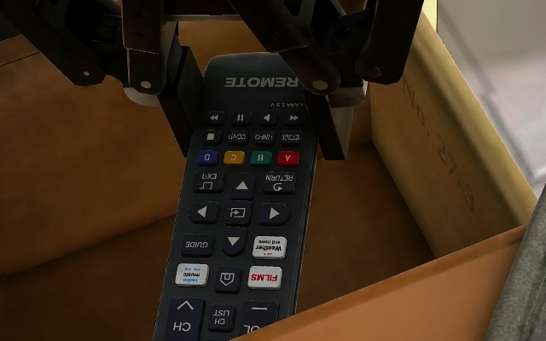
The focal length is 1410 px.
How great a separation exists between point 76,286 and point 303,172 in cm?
20.1

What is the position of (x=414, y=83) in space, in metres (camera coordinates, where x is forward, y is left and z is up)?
(0.541, -0.054, 0.034)

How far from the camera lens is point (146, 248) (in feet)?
2.05

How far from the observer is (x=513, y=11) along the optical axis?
4.795 ft

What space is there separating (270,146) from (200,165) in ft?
0.08

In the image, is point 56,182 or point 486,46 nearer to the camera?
point 56,182

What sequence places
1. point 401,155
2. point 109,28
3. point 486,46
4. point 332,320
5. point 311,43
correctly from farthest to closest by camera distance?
point 486,46 > point 401,155 > point 109,28 > point 311,43 > point 332,320

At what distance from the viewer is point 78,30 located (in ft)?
1.49

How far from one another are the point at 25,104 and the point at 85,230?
0.10m

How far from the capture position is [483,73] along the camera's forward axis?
142.2cm

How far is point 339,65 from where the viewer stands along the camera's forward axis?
428 millimetres

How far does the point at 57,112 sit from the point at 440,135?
0.15 meters

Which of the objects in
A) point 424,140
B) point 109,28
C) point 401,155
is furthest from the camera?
point 401,155

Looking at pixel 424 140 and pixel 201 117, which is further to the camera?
pixel 424 140

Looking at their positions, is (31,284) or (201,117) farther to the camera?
(31,284)

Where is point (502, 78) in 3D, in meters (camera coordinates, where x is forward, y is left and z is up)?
(1.417, -0.231, 0.093)

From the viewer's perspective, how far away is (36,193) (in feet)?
1.92

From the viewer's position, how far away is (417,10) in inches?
15.47

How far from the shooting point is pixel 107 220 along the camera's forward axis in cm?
61.9

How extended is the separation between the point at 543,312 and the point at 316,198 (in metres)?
0.33

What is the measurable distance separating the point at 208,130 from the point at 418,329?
6.50 inches

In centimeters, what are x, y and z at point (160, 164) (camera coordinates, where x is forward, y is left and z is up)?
(60.2, 4.8, 0.3)

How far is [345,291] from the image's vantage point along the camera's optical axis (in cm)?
60.5
